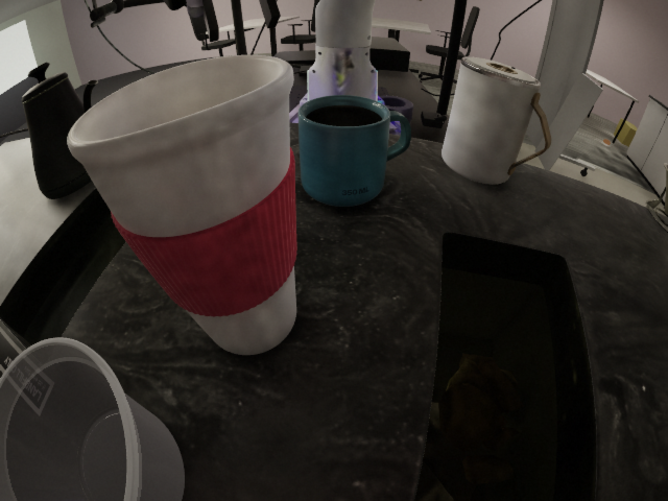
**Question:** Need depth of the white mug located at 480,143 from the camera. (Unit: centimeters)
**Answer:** 28.7 centimeters

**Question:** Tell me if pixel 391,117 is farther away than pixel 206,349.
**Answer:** yes

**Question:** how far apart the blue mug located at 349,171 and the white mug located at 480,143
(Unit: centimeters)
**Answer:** 15.7 centimeters

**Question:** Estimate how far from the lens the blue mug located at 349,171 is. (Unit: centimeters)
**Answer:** 25.0 centimeters

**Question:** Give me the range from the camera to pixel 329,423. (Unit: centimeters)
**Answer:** 16.0 centimeters

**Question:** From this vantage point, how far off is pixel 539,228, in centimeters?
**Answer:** 27.4 centimeters

